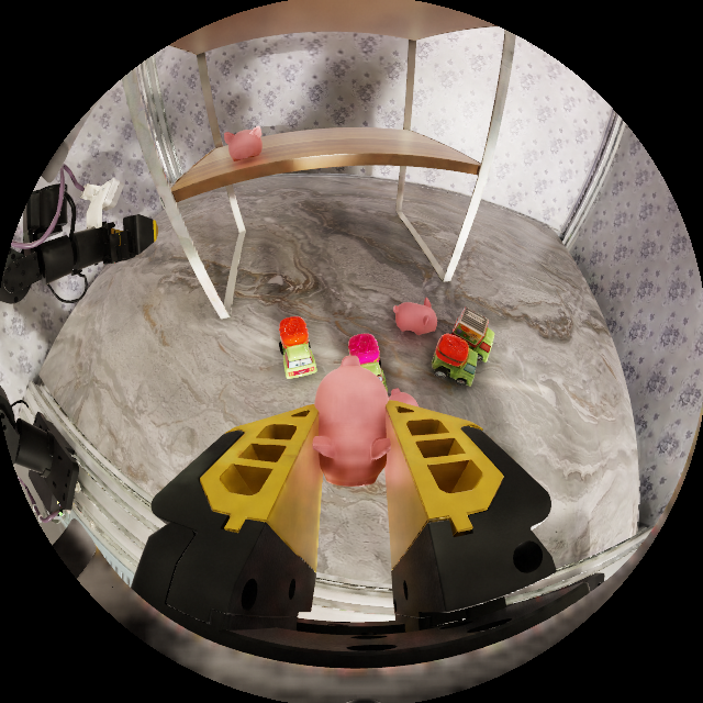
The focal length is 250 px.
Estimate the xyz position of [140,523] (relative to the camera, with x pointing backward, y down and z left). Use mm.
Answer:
(-138, 175, 215)

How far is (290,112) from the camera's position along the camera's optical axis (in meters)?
0.379

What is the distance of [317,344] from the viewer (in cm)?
24.9

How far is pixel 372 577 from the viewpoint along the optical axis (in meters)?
0.137

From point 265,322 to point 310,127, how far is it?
53.1 centimetres

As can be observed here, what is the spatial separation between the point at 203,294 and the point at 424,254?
319mm

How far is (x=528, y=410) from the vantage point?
0.210m

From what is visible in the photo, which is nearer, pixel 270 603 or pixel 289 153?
pixel 270 603

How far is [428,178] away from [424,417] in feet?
2.084

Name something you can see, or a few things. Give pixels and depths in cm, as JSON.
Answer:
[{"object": "green plastic toy", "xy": [450, 349], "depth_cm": 20.4}, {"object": "pink plastic toy", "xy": [360, 415], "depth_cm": 7.9}]

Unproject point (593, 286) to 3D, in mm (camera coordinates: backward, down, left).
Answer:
(-381, -161, -598)

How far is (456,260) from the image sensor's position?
26.7 cm

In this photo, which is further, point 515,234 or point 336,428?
point 515,234

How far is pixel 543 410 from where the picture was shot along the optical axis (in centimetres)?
20.9

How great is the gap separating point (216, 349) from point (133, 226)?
237 millimetres

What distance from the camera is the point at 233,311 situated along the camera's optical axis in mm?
272

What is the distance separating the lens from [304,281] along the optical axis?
296mm

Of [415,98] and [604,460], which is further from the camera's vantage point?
[415,98]
